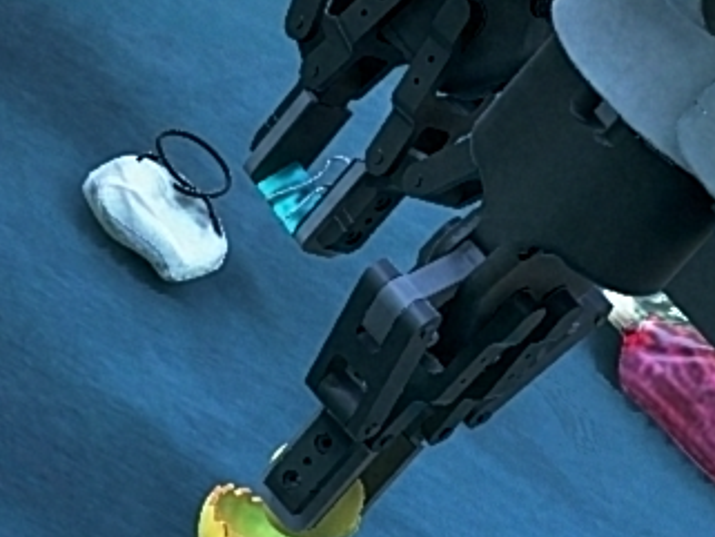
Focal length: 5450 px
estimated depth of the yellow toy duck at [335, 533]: 166 centimeters
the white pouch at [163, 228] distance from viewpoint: 181 centimeters
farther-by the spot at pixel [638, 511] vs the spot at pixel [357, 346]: 35 centimeters
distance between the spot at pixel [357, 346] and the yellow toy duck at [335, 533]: 9 centimeters
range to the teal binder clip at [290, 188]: 186 centimeters
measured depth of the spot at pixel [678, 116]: 156 centimeters
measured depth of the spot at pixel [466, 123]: 184 centimeters
